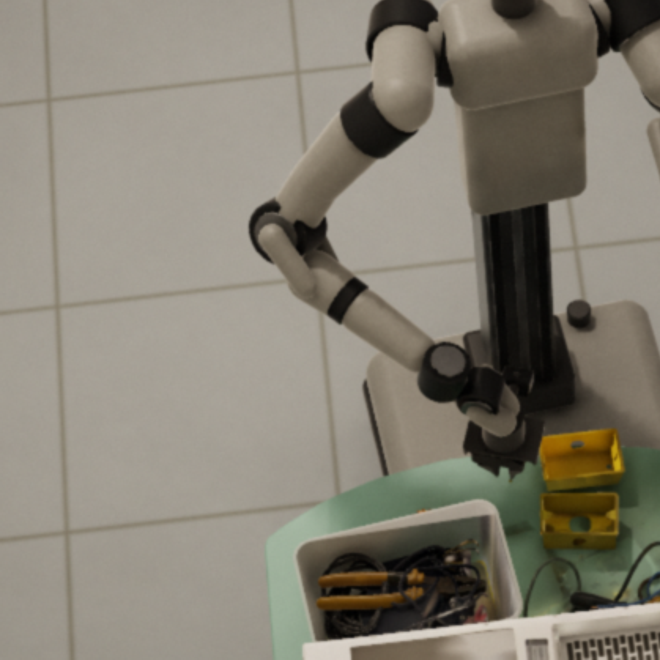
Along its longest axis, how long is the open yellow electrical box @ 596,539? (Unit: feet) Digits only. 0.4
Tell me how far it is between the open yellow electrical box @ 596,539 and the yellow wall box @ 588,471. (Unit: feet) Digits only. 0.4
